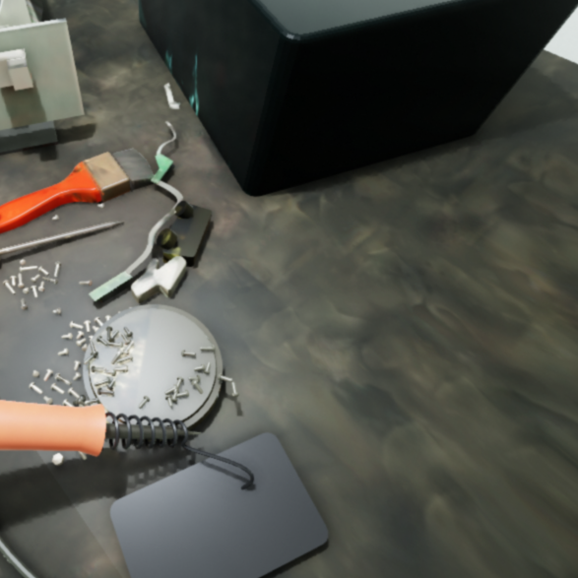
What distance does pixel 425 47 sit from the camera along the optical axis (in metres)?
0.375

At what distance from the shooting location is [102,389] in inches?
9.56

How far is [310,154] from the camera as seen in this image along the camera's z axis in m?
0.401

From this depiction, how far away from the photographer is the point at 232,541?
0.768 feet

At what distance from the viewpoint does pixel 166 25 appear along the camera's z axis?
452 mm

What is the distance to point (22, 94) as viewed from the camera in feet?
1.032

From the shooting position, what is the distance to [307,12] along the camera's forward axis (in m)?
0.314

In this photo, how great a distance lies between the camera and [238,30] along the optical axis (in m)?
0.336

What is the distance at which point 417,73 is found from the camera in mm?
395
